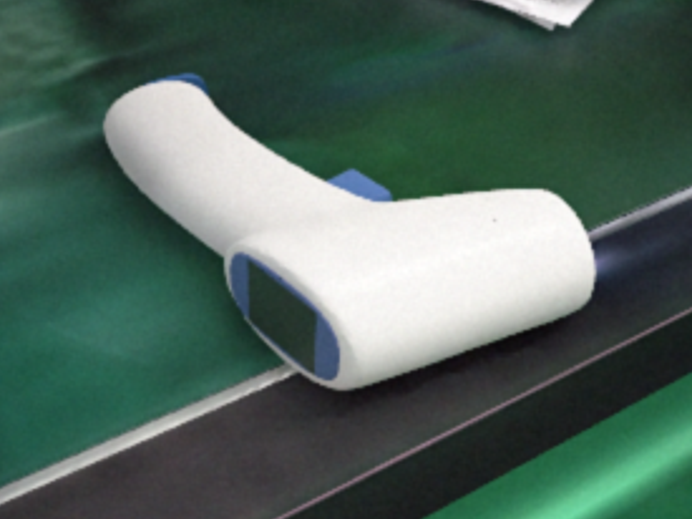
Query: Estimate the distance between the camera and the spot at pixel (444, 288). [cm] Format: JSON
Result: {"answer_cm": 27.9}
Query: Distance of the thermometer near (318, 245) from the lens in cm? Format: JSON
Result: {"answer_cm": 28.3}
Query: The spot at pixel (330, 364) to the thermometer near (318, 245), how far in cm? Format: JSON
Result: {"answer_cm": 3.0}
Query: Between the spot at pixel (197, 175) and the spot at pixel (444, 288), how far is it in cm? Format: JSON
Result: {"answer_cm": 8.2}
